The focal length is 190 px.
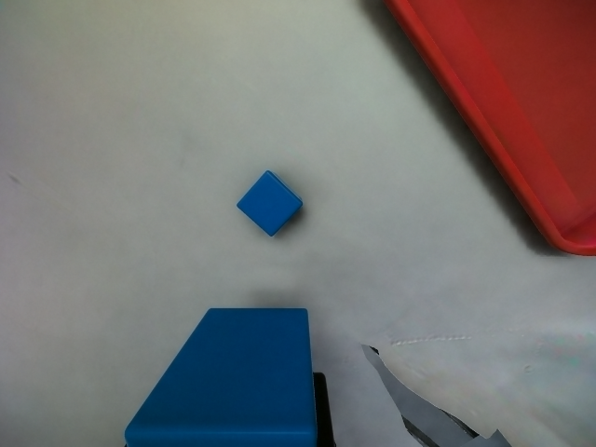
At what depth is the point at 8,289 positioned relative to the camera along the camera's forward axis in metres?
0.159

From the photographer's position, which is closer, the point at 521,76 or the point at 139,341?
the point at 521,76

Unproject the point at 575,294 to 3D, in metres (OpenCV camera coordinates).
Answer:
(0.232, 0.059, 0.158)

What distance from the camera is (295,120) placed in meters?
0.130

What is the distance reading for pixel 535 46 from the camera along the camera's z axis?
0.117m

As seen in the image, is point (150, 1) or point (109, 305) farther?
point (109, 305)

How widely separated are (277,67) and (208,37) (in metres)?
0.047

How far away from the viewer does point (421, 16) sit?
11.4 cm

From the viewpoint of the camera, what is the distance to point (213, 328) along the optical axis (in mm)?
81

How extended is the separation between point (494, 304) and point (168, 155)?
0.286 meters

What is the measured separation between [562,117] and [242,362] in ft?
0.771

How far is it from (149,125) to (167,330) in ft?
0.546

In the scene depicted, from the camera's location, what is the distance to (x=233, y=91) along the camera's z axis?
0.126 metres

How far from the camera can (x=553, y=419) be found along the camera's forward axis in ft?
0.597

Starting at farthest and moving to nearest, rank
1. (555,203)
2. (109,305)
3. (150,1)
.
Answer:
(109,305), (555,203), (150,1)

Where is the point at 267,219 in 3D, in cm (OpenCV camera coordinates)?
(-1.8, -0.3, 11.5)

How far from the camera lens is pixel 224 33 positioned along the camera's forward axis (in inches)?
4.68

